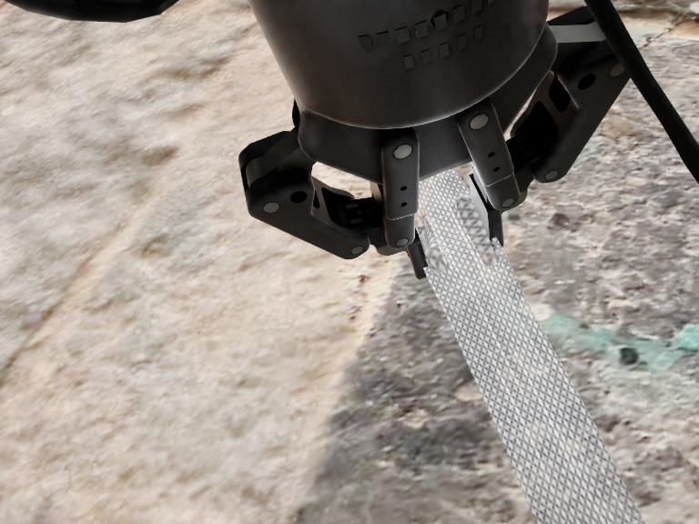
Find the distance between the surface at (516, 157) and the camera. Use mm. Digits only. 208
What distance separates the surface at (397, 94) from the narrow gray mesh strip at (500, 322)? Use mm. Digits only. 127
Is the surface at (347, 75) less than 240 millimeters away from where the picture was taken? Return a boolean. true
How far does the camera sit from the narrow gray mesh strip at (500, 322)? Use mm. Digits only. 219
